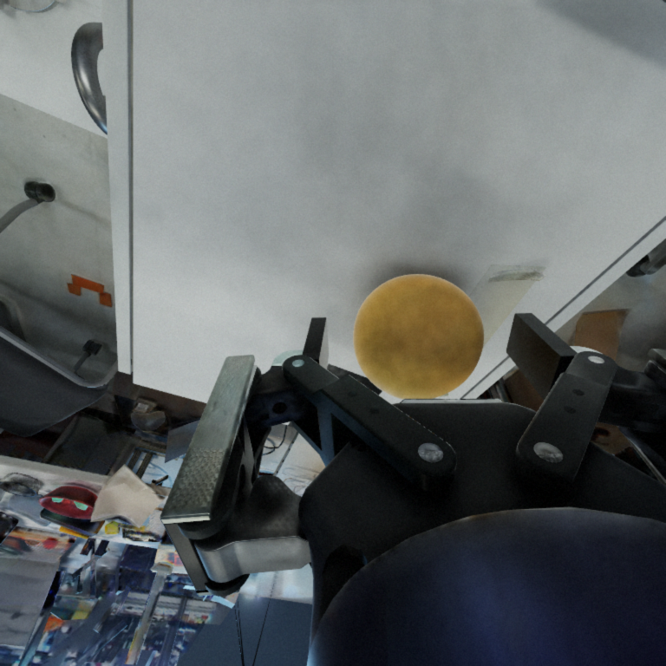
Q: How much distance separates the camera from the surface at column 48, row 543, in cm?
A: 136.8 cm
Q: Quick one: the surface at column 210, row 313 or the surface at column 597, row 108, which is farther out from the camera?
A: the surface at column 210, row 313
Q: The orange ball shaped fruit at column 422, row 317 is how far from the camera, in cm?
A: 14.0 cm
Q: Distance of the surface at column 143, row 45 from the lens, in cm?
A: 12.3 cm
Q: Does the surface at column 229, row 323 or the surface at column 330, row 139 sit farther from the camera?
A: the surface at column 229, row 323
